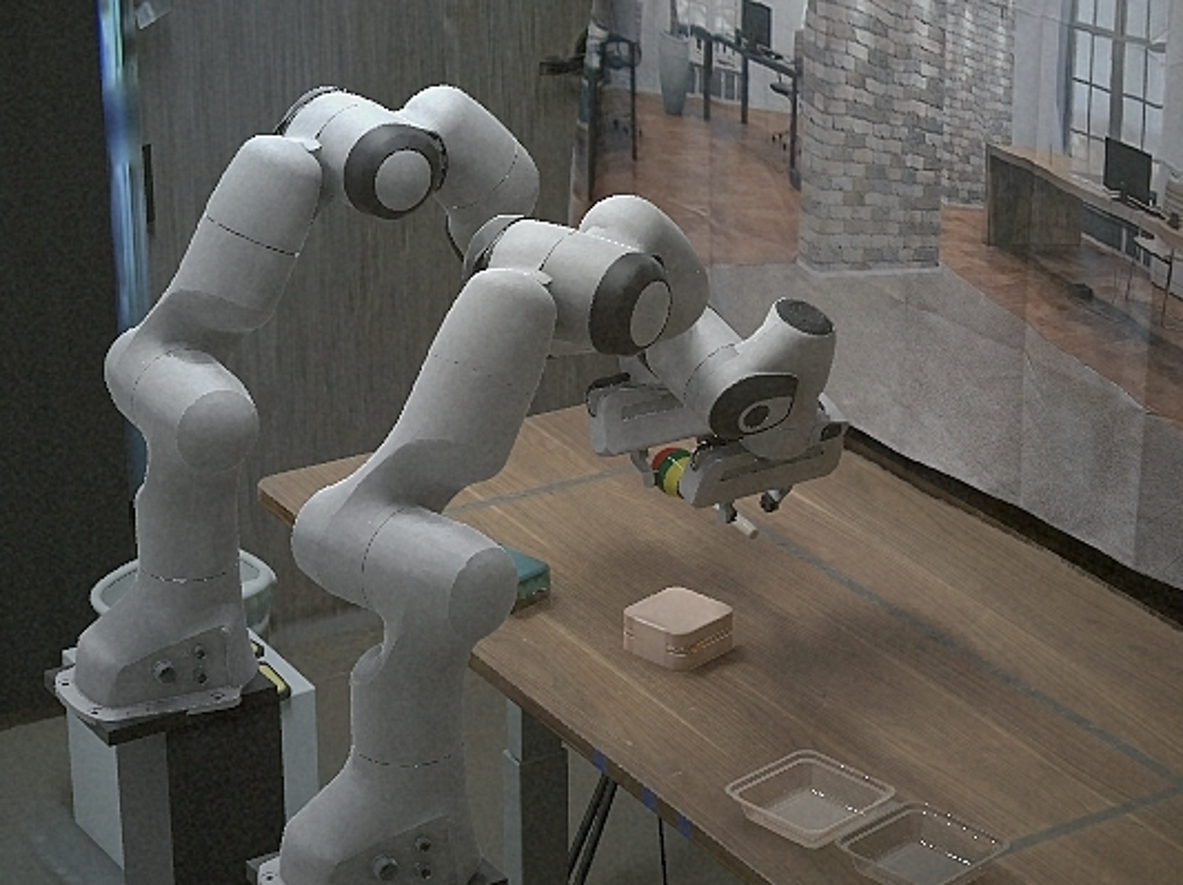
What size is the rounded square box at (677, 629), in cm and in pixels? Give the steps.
True span ~ 12.2 cm
Edge pixels: (624, 629), (731, 629)
Span in pixels = 731 - 624 = 107 px
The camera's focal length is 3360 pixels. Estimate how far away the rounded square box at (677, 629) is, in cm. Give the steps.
Depth = focal length * true span / span in pixels = 3360 * 12.2 / 107 = 383.1 cm
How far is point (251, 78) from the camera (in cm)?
538.1
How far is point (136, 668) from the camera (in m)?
3.64
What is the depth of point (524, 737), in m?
4.59
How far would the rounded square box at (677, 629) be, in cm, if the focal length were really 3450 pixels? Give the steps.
Depth = focal length * true span / span in pixels = 3450 * 12.2 / 107 = 393.4 cm
